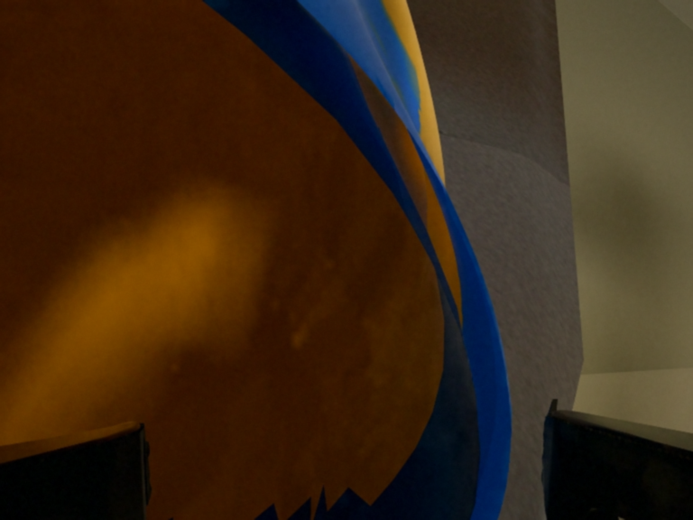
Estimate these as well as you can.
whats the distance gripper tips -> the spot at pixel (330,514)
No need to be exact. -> Measured from the fingertips, the spot at pixel (330,514) is 7 cm away.
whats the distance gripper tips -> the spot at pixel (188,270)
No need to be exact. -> Measured from the fingertips, the spot at pixel (188,270) is 19 cm away.
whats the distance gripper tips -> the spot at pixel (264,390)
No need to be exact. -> Measured from the fingertips, the spot at pixel (264,390) is 13 cm away.
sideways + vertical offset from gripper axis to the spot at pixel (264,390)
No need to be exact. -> To center the spot at pixel (264,390) on the tool axis, the gripper moves 3 cm left and 4 cm down.
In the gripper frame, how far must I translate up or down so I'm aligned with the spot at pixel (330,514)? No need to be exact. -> The up/down move of the end effector in its own frame that lines it up with the spot at pixel (330,514) is 4 cm down.
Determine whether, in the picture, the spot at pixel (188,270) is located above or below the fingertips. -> In the picture, the spot at pixel (188,270) is above the fingertips.
